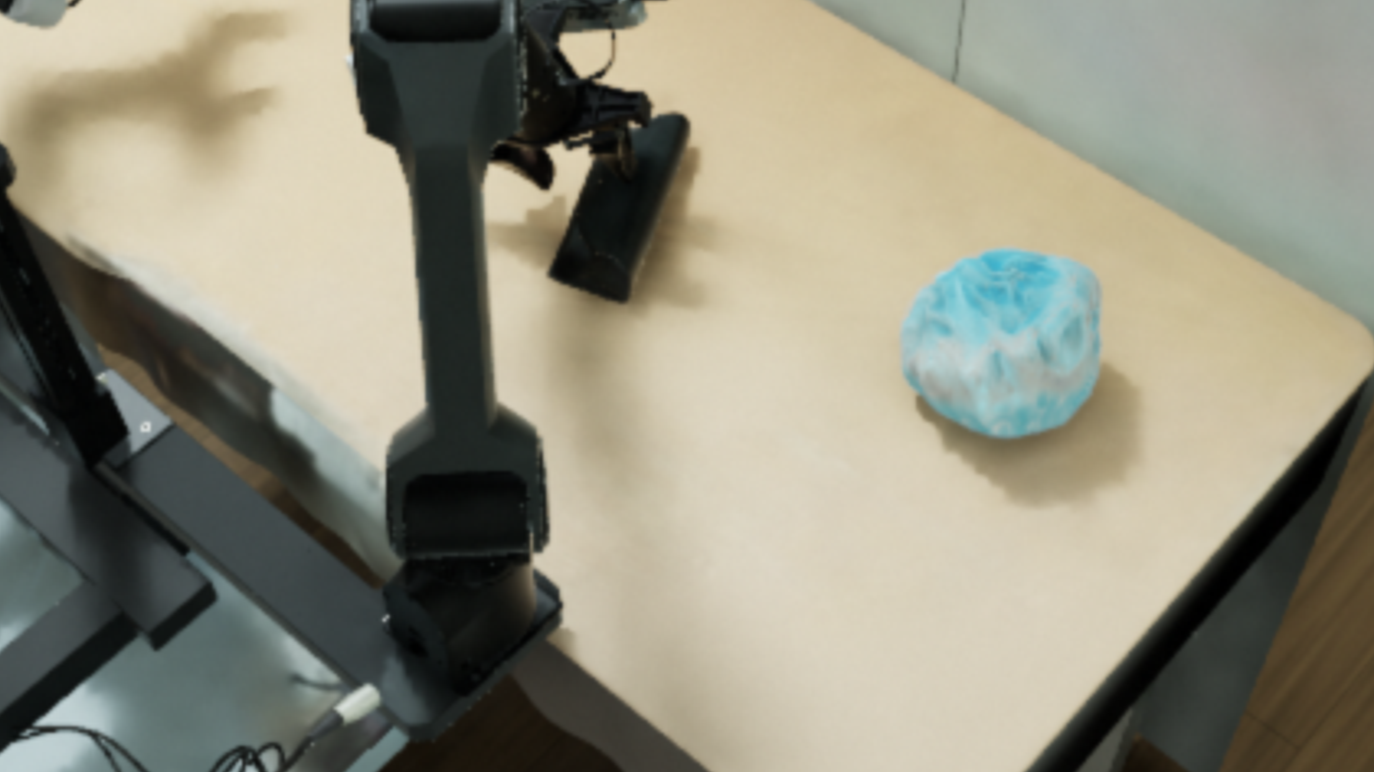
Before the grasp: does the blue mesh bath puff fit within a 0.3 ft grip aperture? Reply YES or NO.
NO

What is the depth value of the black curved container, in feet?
4.9

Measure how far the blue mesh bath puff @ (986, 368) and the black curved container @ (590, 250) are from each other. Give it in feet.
1.1

